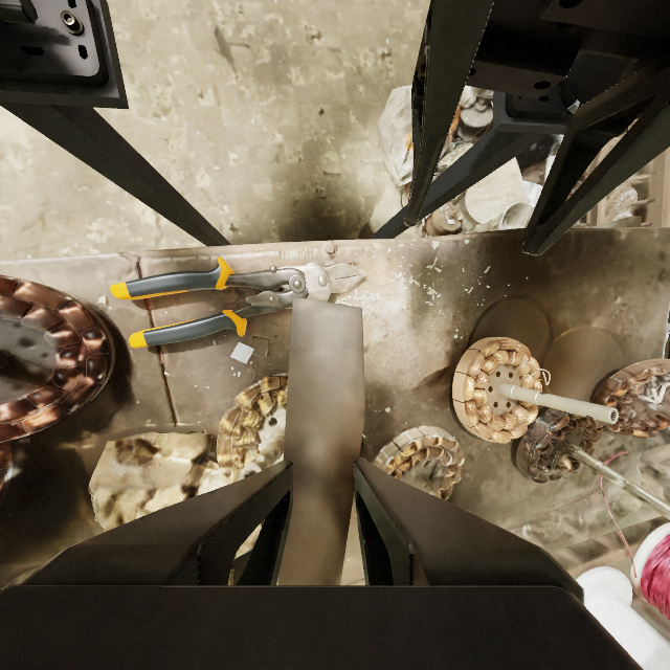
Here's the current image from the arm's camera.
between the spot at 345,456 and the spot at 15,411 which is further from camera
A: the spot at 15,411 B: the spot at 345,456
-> A
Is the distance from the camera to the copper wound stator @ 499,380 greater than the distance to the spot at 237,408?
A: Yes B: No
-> A
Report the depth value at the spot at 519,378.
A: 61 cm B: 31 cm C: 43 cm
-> B
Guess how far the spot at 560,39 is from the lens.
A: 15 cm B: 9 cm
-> B
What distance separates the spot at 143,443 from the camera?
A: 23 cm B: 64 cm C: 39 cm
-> A
